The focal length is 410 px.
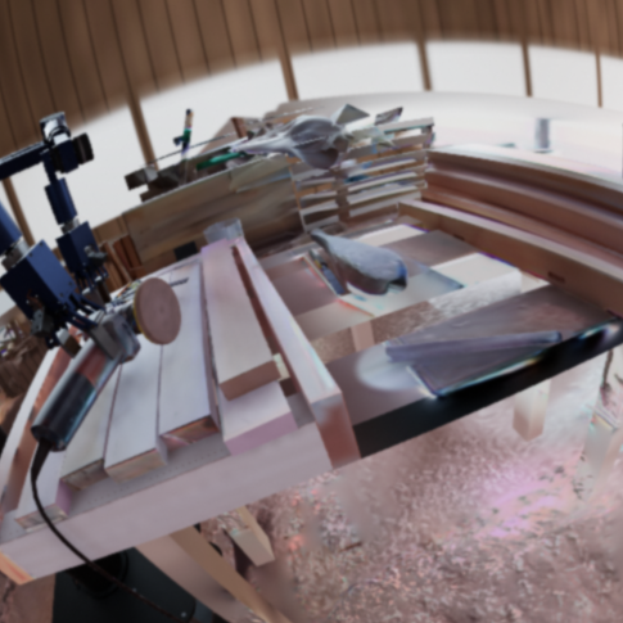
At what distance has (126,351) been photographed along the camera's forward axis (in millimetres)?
550

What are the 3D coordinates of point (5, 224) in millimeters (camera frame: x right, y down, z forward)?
(-376, -121, 400)

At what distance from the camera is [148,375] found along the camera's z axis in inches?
22.12

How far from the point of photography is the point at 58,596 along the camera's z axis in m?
0.86

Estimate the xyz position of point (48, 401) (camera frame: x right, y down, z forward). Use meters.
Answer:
(-0.334, 0.095, 0.432)

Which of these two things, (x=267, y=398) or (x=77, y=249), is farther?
(x=77, y=249)

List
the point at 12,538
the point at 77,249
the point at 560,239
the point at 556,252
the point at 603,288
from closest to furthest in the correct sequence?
1. the point at 12,538
2. the point at 603,288
3. the point at 556,252
4. the point at 77,249
5. the point at 560,239

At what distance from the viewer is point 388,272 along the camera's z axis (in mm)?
807

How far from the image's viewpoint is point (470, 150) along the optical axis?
1.22 metres

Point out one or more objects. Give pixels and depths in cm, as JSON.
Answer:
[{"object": "pale wooden board", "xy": [243, 341], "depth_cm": 51.2}, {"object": "purple grey strip", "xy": [442, 346], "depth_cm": 58.9}]

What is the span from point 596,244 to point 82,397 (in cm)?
95.5

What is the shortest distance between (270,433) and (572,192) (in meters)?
0.82

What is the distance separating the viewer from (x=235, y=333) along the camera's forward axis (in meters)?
0.54

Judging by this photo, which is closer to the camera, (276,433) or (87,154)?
(276,433)

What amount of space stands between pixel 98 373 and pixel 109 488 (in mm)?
153

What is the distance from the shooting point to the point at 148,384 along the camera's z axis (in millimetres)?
539

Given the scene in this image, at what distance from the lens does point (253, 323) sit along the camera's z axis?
54.7cm

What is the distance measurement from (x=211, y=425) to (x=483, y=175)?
1.03 m
